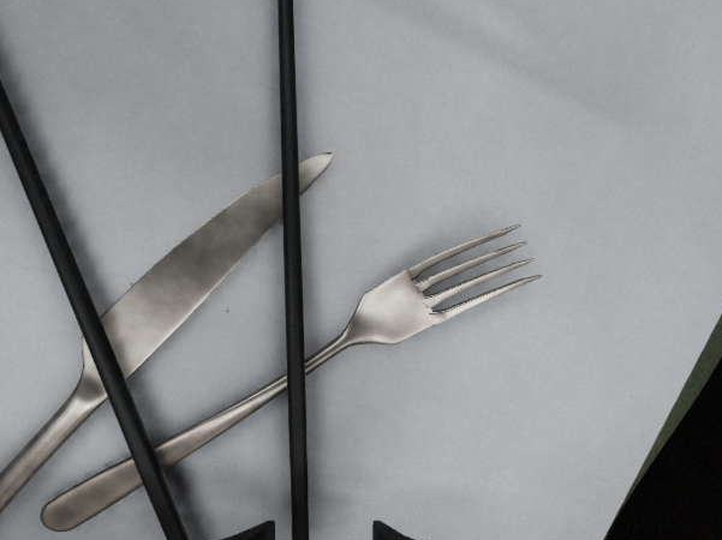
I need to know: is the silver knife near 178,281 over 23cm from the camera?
nope
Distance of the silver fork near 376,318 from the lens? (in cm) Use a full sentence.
The depth at the silver fork near 376,318 is 15.1cm.
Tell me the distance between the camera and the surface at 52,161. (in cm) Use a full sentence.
The depth of the surface at 52,161 is 12.1cm.
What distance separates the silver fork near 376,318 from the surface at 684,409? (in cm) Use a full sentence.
Measured in 3D, the distance from the silver fork near 376,318 to the surface at 684,409 is 127.2cm.
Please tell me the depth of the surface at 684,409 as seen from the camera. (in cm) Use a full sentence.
The distance from the camera to the surface at 684,409 is 105.4cm.
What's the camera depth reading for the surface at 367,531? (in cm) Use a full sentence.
From the lens, the surface at 367,531 is about 17.1cm away.
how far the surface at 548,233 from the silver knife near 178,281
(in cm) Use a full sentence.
The Euclidean distance from the surface at 548,233 to the silver knife near 178,281 measures 13.9cm.
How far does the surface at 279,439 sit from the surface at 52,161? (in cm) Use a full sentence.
The surface at 52,161 and the surface at 279,439 are 12.1cm apart.
